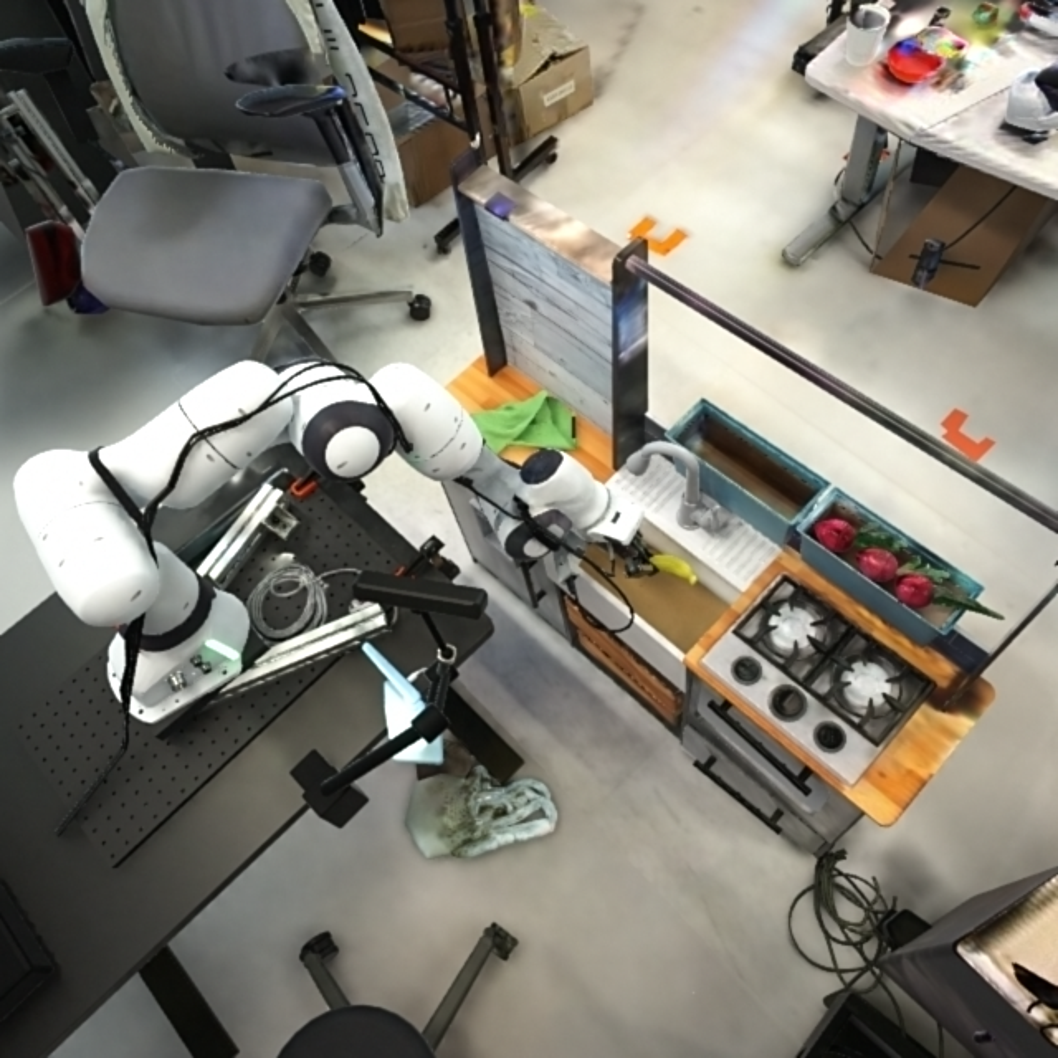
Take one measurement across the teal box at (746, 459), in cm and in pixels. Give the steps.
True size ≈ 13.9 cm
Edge pixels: (717, 502), (763, 437)
Apparent size = √((763 − 717)² + (502 − 437)²) = 80 px
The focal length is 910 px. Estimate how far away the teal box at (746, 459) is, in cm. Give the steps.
Depth = focal length × true size ÷ apparent size = 910 × 13.9 ÷ 80 = 158.1 cm
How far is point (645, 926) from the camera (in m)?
1.84
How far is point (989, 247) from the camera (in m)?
2.42
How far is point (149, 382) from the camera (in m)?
2.69
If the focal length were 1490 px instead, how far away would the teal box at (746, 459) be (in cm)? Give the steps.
Depth = focal length × true size ÷ apparent size = 1490 × 13.9 ÷ 80 = 258.9 cm
